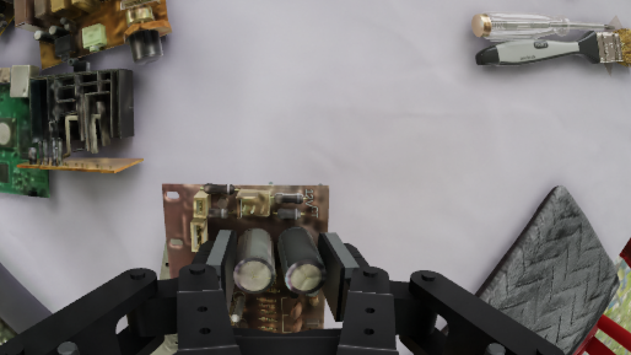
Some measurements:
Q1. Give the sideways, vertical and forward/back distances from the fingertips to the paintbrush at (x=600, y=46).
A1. 26.3cm to the right; 12.4cm up; 7.5cm forward

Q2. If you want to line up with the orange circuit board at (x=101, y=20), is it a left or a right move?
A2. Left

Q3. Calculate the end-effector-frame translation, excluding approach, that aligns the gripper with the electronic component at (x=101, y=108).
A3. 11.0cm to the left; 6.3cm up

